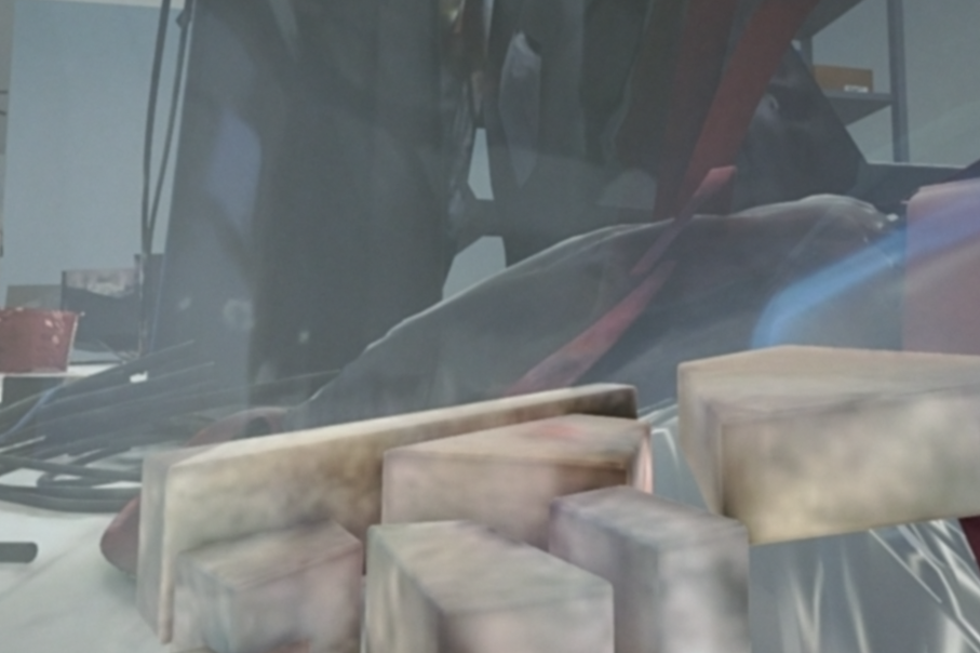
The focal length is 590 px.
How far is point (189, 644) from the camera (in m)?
0.093
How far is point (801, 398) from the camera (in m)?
0.073
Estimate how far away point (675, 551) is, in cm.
6.1
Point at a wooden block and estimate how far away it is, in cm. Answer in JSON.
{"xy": [237, 585], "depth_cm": 8.4}
